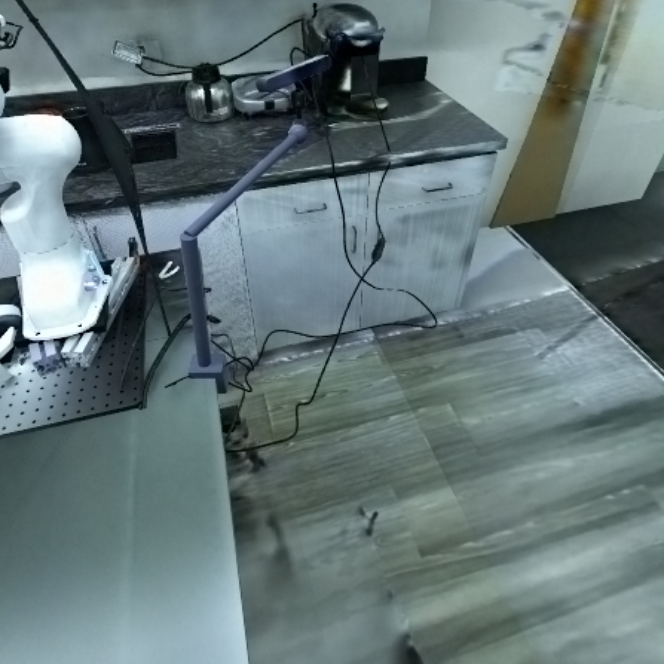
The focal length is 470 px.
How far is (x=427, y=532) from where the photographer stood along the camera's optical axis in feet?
4.951

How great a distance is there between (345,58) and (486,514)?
152.3cm

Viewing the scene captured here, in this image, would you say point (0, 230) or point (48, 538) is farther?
point (0, 230)

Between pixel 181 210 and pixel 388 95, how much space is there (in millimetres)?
964

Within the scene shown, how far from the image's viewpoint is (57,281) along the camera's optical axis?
91.0 centimetres

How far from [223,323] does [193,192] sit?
0.546 metres

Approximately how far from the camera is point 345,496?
1575mm

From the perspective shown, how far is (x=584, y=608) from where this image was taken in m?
1.391

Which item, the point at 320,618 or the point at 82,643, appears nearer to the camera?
the point at 82,643

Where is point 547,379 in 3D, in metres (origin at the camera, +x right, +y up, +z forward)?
(0.833, -0.158, 1.889)

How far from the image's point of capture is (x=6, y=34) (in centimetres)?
94.6

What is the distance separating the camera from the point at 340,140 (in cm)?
143.7

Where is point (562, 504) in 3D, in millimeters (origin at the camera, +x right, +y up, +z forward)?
(711, -511, 1572)

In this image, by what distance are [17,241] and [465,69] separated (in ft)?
5.977

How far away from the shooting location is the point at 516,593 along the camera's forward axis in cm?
141.0

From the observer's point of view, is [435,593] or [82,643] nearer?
[82,643]

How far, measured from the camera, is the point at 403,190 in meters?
1.480
